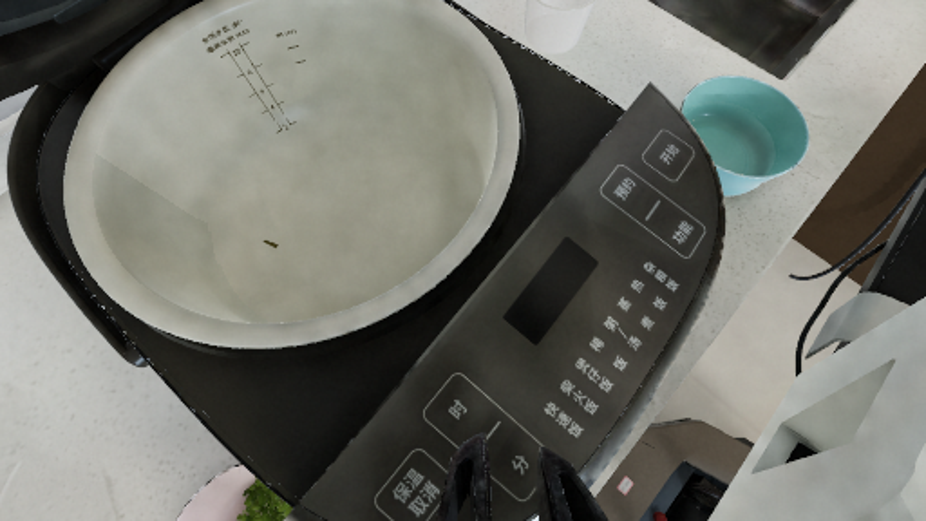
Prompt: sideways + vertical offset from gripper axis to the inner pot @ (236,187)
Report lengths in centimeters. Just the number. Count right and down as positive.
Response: -18.5, -3.7

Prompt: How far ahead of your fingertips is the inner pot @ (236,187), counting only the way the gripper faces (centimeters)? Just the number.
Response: 23.1

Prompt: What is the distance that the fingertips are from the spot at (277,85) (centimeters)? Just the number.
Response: 30.9

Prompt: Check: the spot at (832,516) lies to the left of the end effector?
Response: No

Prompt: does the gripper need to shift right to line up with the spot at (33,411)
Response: No

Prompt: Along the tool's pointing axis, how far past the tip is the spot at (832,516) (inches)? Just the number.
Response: 0.6

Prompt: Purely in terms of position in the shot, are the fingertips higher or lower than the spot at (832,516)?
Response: Higher

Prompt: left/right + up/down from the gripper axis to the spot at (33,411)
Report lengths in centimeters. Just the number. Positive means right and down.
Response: -35.8, 13.8

